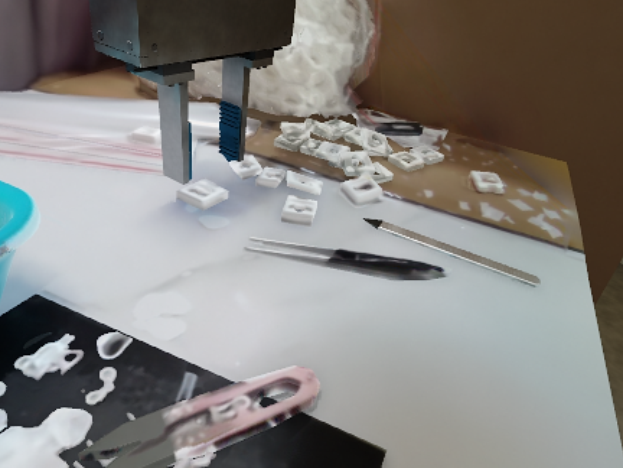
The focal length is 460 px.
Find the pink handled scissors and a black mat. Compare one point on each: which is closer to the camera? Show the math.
Pink handled scissors: at (212, 415), depth ≈ 20.9 cm
Black mat: at (144, 369), depth ≈ 23.2 cm
Comparison: 20.9 < 23.2
Closer to the camera: pink handled scissors
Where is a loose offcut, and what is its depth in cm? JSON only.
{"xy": [107, 341], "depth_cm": 24.1}
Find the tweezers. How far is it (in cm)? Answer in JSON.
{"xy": [391, 272], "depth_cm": 32.8}
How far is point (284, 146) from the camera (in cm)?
48.6
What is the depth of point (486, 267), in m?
0.353
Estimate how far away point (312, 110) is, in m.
0.520
